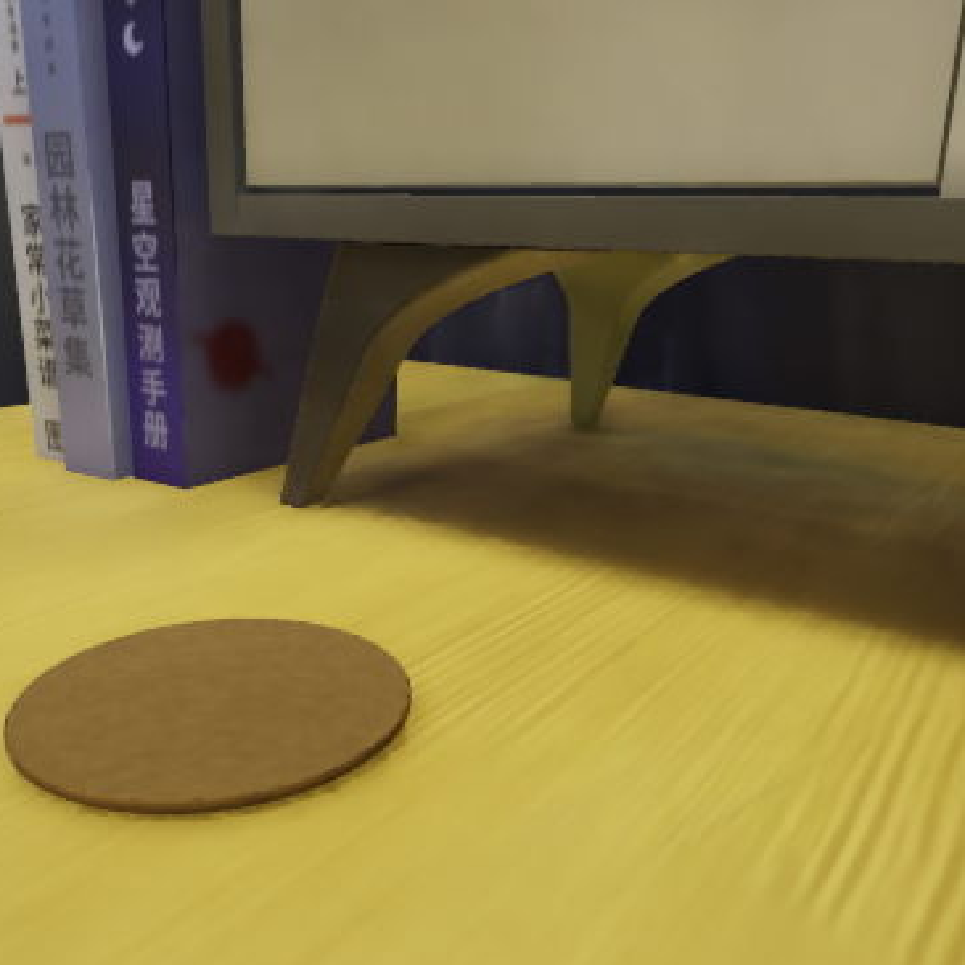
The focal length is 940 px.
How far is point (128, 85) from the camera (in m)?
0.404
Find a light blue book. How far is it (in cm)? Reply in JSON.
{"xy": [56, 80], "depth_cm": 41.2}
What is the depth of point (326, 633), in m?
0.280
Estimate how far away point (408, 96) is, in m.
0.326
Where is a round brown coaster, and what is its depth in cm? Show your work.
Pixel: (308, 694)
Edge pixels: (5, 741), (412, 690)
Apparent span = √((412 - 5)² + (741 - 690)²) = 410 px
True span ≈ 9.6 cm
Depth = focal length × true span / apparent span = 940 × 9.6 / 410 = 22.0 cm
